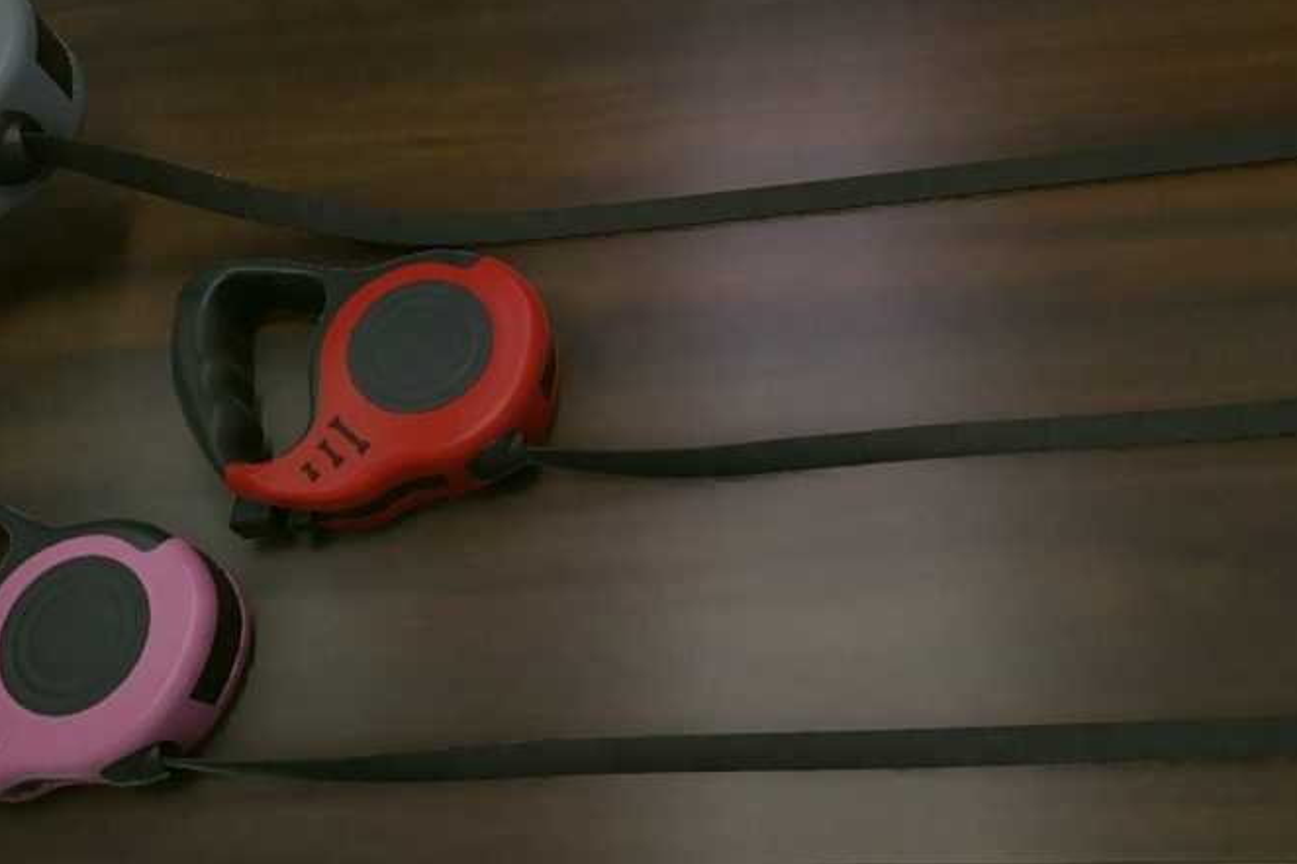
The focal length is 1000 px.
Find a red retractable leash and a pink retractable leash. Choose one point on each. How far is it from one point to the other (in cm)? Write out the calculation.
Red retractable leash: pixel (480, 363), depth ≈ 29.2 cm
Pink retractable leash: pixel (59, 639), depth ≈ 27.9 cm
Offset across the image ≈ 14.0 cm
Depth offset = 29.2 - 27.9 = 1.3 cm
Distance = sqrt(offset across the image^2 + depth offset^2) = sqrt(14.0^2 + 1.3^2) = 14.1 cm
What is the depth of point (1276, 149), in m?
0.31
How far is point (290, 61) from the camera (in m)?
0.40
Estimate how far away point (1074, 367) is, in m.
0.30
